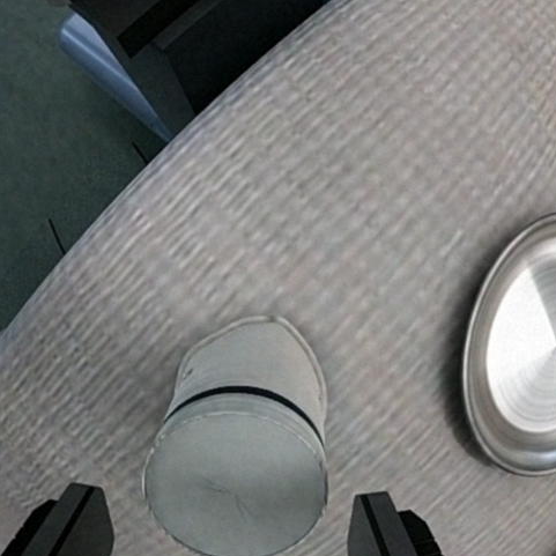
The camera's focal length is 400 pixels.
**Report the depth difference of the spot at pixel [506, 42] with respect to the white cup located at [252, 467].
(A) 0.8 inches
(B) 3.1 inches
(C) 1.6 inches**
(B)

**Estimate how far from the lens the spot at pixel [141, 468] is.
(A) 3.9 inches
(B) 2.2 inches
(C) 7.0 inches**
(C)

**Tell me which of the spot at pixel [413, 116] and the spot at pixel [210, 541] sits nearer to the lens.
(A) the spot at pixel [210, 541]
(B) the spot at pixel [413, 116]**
(A)

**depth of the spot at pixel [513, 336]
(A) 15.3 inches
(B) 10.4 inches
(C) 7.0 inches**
(C)

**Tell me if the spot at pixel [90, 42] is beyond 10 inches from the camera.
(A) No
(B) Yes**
(B)

